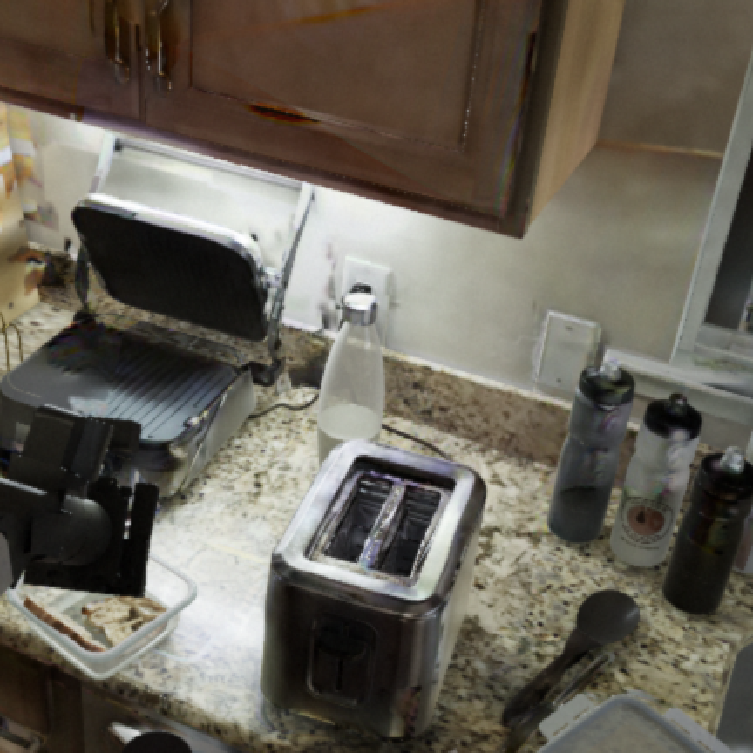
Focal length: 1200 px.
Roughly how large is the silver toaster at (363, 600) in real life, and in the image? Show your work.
Physical size ≈ 30.9 cm
Endpoints: (331, 723), (404, 449)
Apparent size = √((404 − 331)² + (723 − 449)²) = 284 px
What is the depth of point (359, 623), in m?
1.177
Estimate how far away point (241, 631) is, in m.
1.380
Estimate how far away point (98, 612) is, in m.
1.362
